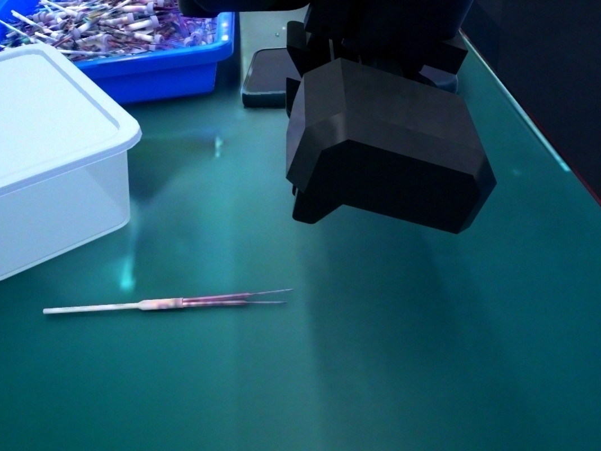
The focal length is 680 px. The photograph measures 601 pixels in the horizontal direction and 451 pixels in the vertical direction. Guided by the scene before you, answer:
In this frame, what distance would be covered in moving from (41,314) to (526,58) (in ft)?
1.732

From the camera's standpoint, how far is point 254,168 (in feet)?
1.387

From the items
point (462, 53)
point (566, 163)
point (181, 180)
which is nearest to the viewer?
point (462, 53)

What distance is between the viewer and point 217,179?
16.41 inches

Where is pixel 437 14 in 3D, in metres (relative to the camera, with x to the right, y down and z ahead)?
(0.048, -0.073, 0.234)

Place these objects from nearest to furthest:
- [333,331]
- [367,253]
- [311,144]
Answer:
1. [311,144]
2. [333,331]
3. [367,253]

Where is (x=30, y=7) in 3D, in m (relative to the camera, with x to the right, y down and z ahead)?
(-0.260, -0.209, 0.658)

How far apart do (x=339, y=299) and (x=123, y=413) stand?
0.108m

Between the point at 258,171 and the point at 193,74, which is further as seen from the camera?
the point at 193,74

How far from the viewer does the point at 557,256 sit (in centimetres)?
32.8

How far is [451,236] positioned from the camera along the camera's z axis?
349 millimetres

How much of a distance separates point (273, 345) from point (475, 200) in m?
0.134

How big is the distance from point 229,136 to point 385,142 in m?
0.280

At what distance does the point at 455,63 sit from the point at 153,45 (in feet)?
1.119

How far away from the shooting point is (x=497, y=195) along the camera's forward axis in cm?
37.4

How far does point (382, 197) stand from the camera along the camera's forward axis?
0.200 meters

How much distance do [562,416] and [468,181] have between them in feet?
0.380

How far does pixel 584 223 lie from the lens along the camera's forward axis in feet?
1.135

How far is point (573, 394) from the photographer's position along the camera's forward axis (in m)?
0.263

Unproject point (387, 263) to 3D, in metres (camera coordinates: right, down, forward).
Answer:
(0.044, 0.019, 0.337)

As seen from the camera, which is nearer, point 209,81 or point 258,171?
point 258,171

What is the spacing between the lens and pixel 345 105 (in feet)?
0.623

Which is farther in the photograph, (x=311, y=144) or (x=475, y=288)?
(x=475, y=288)
